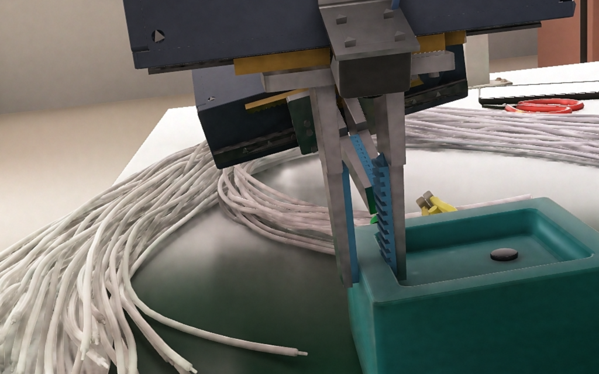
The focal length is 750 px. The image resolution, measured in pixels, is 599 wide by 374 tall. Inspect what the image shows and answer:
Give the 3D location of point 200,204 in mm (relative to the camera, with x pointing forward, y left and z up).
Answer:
(599, 79, -14)

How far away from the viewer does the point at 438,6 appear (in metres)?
0.267

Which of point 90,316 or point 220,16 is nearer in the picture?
point 220,16

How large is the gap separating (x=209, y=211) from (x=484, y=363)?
1.214ft

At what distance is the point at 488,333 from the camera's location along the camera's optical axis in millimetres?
278

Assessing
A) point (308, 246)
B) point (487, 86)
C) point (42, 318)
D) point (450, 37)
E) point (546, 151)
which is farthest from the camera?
point (487, 86)

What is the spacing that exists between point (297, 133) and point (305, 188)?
0.224 m

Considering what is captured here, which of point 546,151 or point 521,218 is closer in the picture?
point 521,218

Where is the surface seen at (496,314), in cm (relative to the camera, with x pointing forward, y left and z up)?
(27.5, -7.2, -4.7)

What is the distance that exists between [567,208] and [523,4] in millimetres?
303

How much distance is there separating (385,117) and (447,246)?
89 millimetres

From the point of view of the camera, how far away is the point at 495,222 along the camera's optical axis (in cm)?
34.7

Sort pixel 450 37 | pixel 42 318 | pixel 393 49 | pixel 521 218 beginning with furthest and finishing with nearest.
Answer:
1. pixel 42 318
2. pixel 521 218
3. pixel 450 37
4. pixel 393 49

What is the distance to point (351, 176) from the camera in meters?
0.395

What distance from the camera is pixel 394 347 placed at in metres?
0.277

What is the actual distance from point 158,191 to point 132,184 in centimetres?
3.0

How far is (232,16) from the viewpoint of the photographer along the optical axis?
0.856 feet

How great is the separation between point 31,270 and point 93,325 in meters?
0.112

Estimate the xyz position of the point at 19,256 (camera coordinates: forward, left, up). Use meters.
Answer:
(0.473, 0.177, -0.044)

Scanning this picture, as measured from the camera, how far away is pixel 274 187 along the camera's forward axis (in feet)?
2.201

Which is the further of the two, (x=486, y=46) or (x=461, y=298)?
(x=486, y=46)

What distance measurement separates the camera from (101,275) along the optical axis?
45.5 centimetres

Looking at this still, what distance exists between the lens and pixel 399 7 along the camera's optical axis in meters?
0.257
